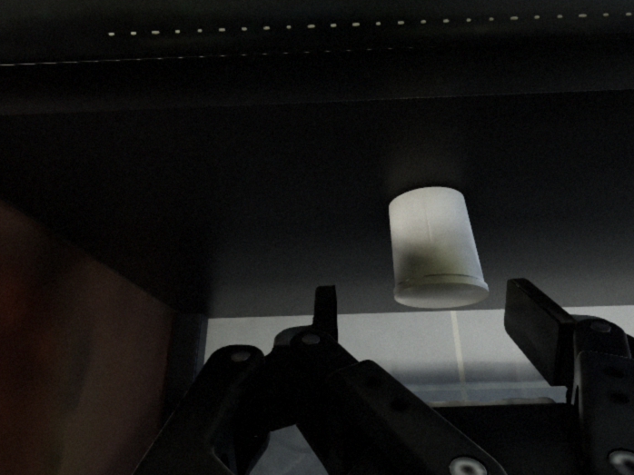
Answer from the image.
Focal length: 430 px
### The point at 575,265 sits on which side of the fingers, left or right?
right

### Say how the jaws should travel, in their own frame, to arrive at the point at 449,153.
right 1.4 cm; up 5.5 cm; forward 1.9 cm

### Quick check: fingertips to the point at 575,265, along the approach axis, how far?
12.8 cm

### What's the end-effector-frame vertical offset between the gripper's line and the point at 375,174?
up 4.5 cm

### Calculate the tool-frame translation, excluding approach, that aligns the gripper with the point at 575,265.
right 14.0 cm; down 3.3 cm

